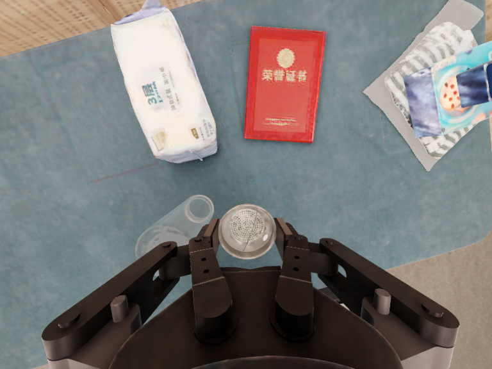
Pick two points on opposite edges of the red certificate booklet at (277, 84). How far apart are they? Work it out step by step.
True span ~ 15.4 cm
Edge pixels: (247, 82), (319, 87)
Span in pixels = sqrt((319 - 247)**2 + (87 - 82)**2) = 72 px
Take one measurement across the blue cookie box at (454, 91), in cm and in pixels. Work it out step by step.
True span ~ 13.9 cm
Edge pixels: (442, 59), (467, 126)
Span in pixels = sqrt((467 - 442)**2 + (126 - 59)**2) = 72 px
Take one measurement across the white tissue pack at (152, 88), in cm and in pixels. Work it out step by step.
True span ~ 11.2 cm
Edge pixels: (129, 97), (195, 72)
Span in pixels = sqrt((195 - 129)**2 + (97 - 72)**2) = 71 px
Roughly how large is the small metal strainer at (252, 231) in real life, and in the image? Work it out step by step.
True span ~ 5.0 cm
Edge pixels: (218, 231), (276, 231)
Span in pixels = 276 - 218 = 58 px
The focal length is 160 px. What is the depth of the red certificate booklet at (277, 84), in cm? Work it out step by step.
Distance = focal length * true span / span in pixels = 160 * 15.4 / 72 = 34.2 cm
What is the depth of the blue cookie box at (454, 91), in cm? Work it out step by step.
Distance = focal length * true span / span in pixels = 160 * 13.9 / 72 = 30.9 cm
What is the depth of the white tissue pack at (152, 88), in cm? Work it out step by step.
Distance = focal length * true span / span in pixels = 160 * 11.2 / 71 = 25.2 cm
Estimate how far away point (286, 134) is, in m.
0.354
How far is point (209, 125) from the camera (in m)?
0.270
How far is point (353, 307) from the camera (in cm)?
8.0
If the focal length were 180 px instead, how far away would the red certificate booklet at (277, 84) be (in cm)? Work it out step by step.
Distance = focal length * true span / span in pixels = 180 * 15.4 / 72 = 38.5 cm
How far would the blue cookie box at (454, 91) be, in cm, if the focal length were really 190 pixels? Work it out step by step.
Distance = focal length * true span / span in pixels = 190 * 13.9 / 72 = 36.7 cm
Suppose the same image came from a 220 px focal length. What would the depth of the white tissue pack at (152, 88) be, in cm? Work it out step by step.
Distance = focal length * true span / span in pixels = 220 * 11.2 / 71 = 34.7 cm
